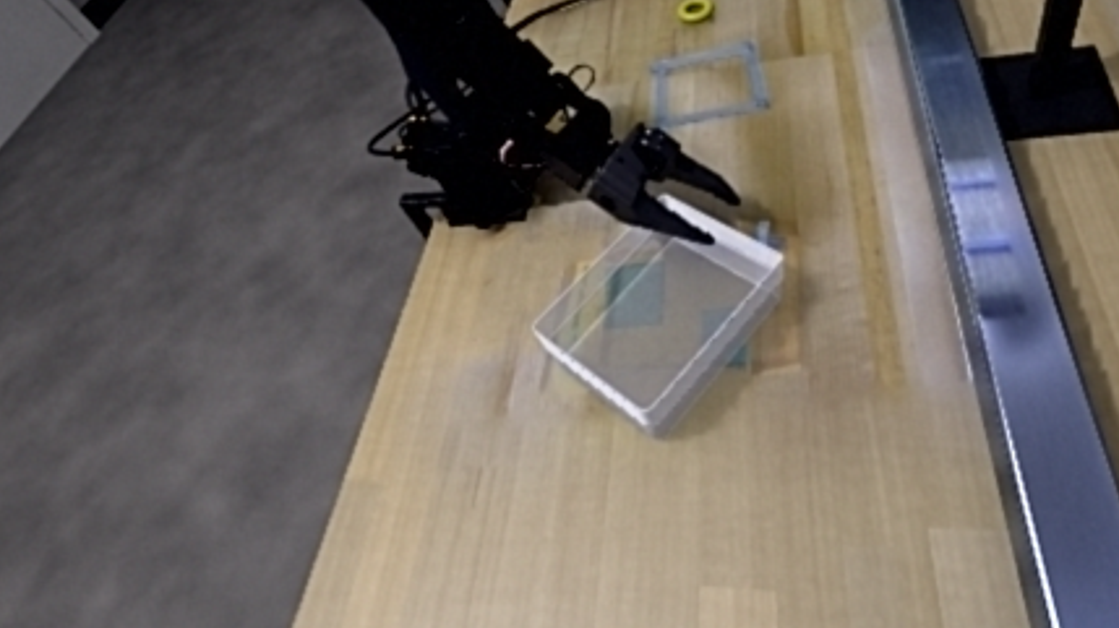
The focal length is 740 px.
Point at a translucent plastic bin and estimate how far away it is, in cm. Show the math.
Pixel: (669, 319)
Edge pixels: (591, 390), (727, 226)
Size in the image = sqrt((727 - 591)^2 + (390 - 226)^2) = 213 px
Physical size: about 15.9 cm
Distance = focal length * physical size / size in the image = 740 * 15.9 / 213 = 55.2 cm
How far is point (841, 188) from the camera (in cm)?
61.2
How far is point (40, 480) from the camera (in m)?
1.700
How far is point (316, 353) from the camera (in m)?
1.722
